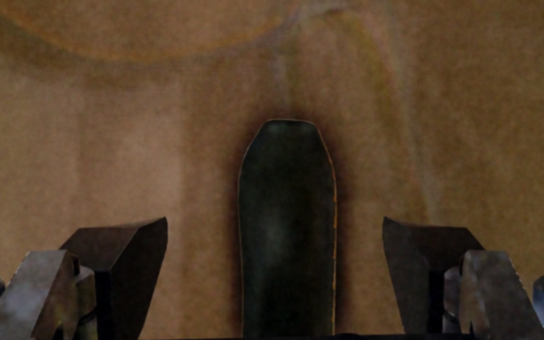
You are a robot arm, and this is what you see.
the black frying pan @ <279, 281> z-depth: 23 cm.
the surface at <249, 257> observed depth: 23 cm.
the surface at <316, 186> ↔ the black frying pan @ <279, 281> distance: 3 cm.
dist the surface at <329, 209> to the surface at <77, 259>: 12 cm.
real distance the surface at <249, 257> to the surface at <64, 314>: 13 cm.
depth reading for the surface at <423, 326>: 13 cm.
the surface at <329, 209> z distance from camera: 23 cm.
